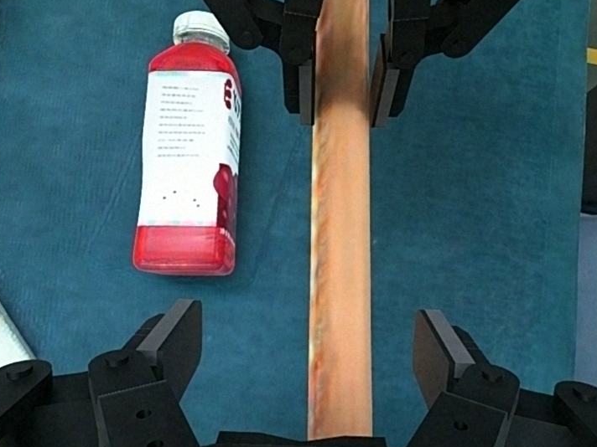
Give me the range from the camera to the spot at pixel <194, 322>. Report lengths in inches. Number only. 6
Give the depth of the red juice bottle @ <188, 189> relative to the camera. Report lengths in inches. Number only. 12
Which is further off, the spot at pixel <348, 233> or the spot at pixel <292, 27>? spot at pixel <348, 233>
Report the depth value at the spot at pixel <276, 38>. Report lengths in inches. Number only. 7
